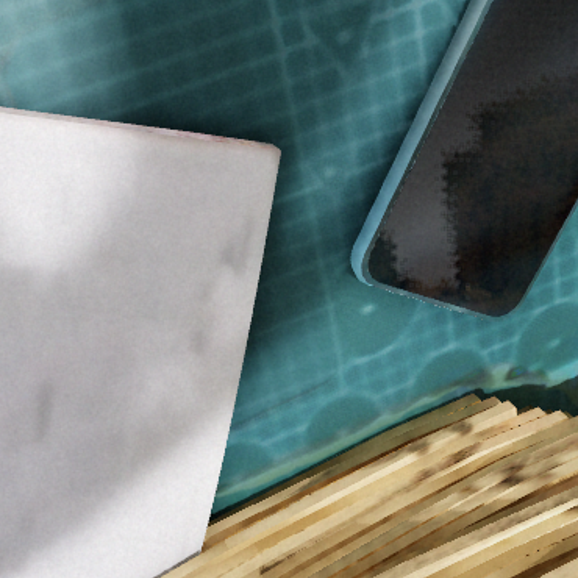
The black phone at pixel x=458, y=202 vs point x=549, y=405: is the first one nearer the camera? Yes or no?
yes
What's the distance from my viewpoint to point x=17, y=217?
0.318 metres
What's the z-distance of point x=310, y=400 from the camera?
0.411 metres
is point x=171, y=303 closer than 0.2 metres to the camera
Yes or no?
no
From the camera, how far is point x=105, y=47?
0.320 metres
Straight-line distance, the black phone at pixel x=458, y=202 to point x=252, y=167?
0.086 metres
